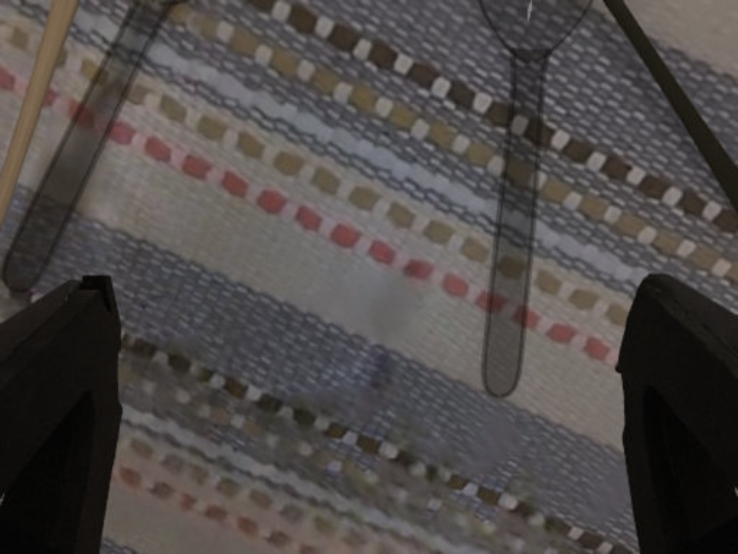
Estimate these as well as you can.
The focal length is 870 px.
- Please say distance from gripper finger tip until the black spoon at (662, 74).
- approximately 17.8 centimeters
- fingertips to the surface at (735, 173) under 40 centimeters?
- yes
- If the end effector travels 30 centimeters straight along where it's pointed, does it stop short of the clear plastic spoon at (69, 152)?
- no
